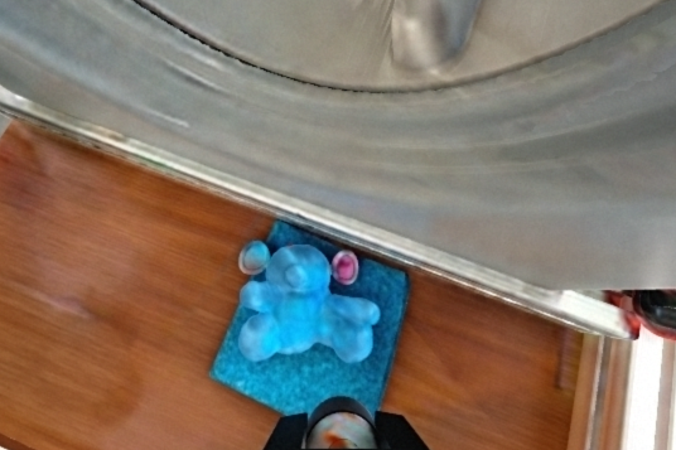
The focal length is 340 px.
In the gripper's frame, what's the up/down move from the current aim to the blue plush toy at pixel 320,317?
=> Up by 4.1 cm.
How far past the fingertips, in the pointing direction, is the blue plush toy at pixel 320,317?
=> 4.2 cm.
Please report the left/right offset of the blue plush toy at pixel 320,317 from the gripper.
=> Left by 0.9 cm.
